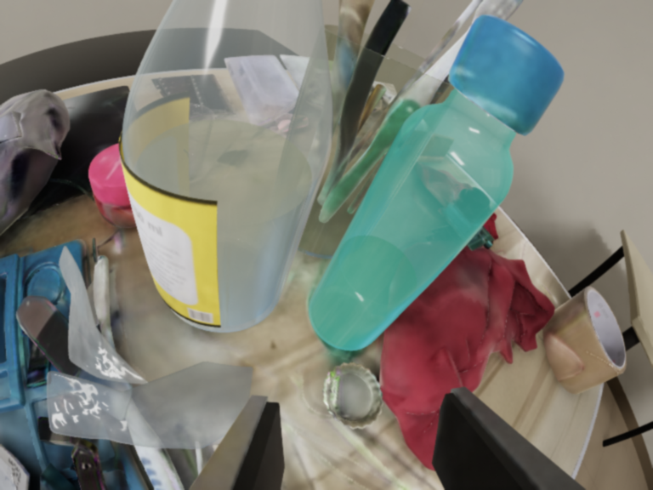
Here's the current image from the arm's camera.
Give me the depth of the brown tape roll at (579, 326).
(A) 22.4 centimetres
(B) 11.0 centimetres
(C) 15.7 centimetres
Answer: (C) 15.7 centimetres
What's the depth to the green clear bottle at (421, 201)?
(A) 7.4 centimetres
(B) 5.1 centimetres
(C) 3.6 centimetres
(D) 2.5 centimetres
Answer: (A) 7.4 centimetres
Estimate, in the real 3D scene, the distance from point (486, 84) to the brown tape roll at (579, 326).
(A) 22.0 centimetres
(B) 12.9 centimetres
Answer: (A) 22.0 centimetres
